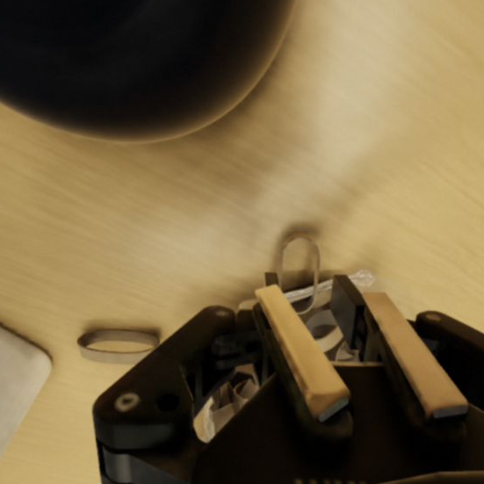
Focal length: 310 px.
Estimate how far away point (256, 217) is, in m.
0.20
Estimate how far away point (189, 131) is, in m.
0.15
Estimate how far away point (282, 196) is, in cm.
19.3
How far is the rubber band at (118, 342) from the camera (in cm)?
23.2
